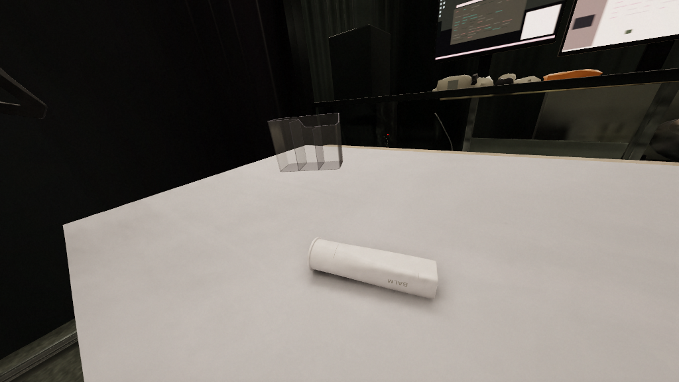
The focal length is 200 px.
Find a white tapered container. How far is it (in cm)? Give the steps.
Position in the image: (348, 266)
Edge pixels: (308, 250), (438, 280)
Apparent span = sqrt((438 - 308)^2 + (280 - 250)^2) = 133 px
Physical span: about 8.8 cm
Depth = focal length * physical span / apparent span = 200 * 8.8 / 133 = 13.2 cm
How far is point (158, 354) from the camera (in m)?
0.113
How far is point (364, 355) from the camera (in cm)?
10.3
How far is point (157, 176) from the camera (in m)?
0.969
